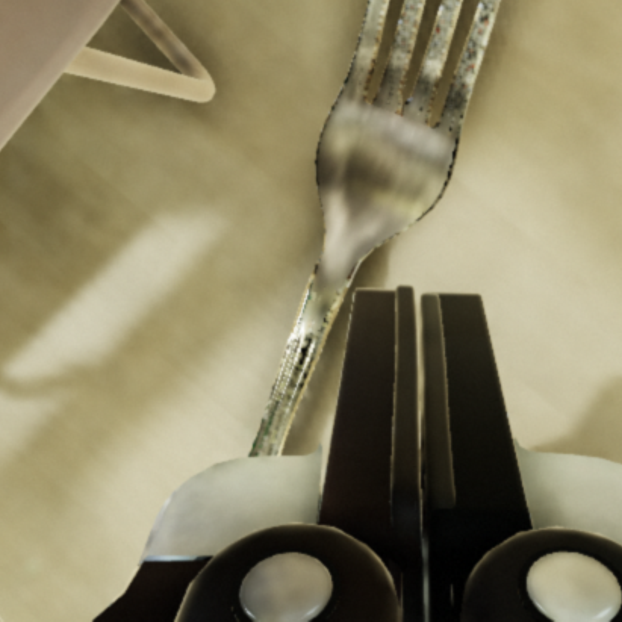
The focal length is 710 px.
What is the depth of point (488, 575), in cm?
3.9
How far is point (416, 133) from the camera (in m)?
0.14
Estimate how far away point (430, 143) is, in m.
0.14
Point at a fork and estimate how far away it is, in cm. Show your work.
Pixel: (370, 144)
Opposite edges: (314, 156), (444, 192)
Size in the image = √((444 - 314)² + (192 - 156)²) = 135 px
Real size ≈ 2.7 cm
Distance = focal length × real size / size in the image = 710 × 2.7 / 135 = 14.2 cm
